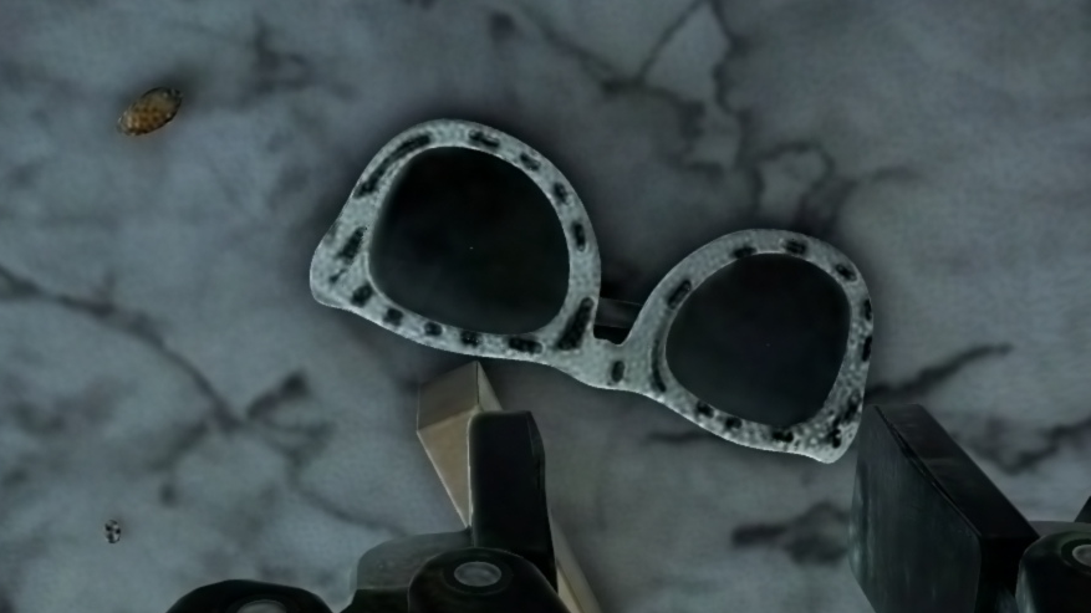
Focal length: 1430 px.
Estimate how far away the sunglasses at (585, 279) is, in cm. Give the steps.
Actual size ≈ 11.4 cm
Endpoints: (348, 198), (866, 375)
Size in the image = sqrt((866 - 348)^2 + (375 - 198)^2) = 547 px
Distance from the camera = focal length * actual size / size in the image = 1430 * 11.4 / 547 = 29.8 cm
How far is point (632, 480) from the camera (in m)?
0.323
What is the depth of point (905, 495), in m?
0.151
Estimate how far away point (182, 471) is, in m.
0.322
